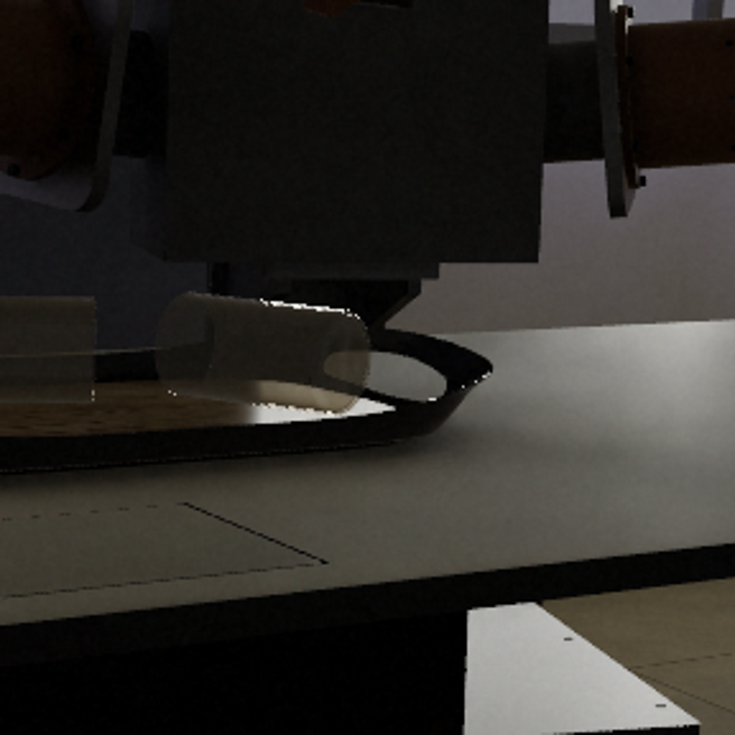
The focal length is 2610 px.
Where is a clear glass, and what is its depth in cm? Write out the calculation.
Pixel: (230, 356)
Edges: (155, 341), (369, 366)
Span in the image = sqrt((369 - 155)^2 + (366 - 341)^2) = 215 px
Actual span: about 13.3 cm
Depth = focal length * actual span / span in the image = 2610 * 13.3 / 215 = 161.5 cm
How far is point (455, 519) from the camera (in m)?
1.340
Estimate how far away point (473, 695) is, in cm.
230.0
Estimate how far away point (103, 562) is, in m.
1.207
